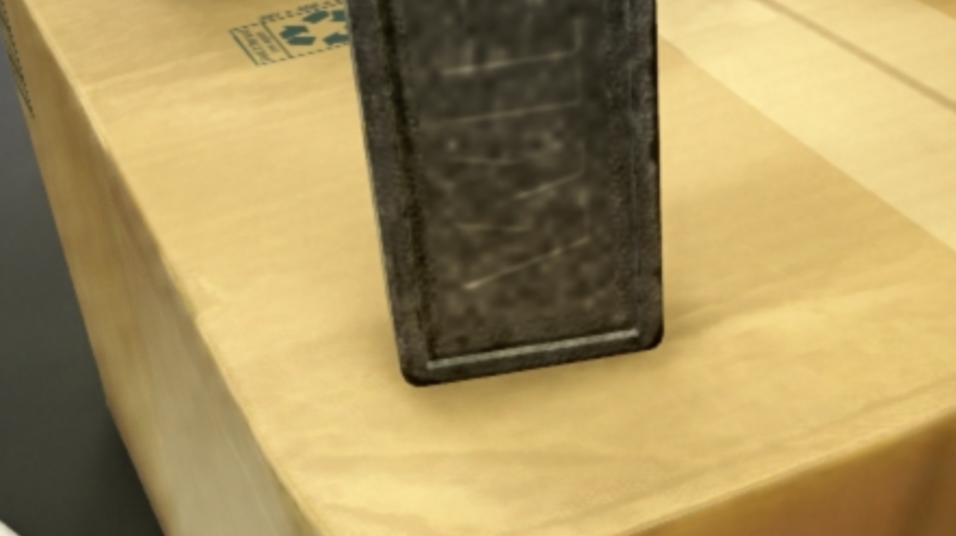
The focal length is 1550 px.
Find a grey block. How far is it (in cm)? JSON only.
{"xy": [559, 182], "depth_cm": 27.2}
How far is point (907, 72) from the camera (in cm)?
37.5
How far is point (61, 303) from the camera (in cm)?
84.3
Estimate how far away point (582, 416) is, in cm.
27.8
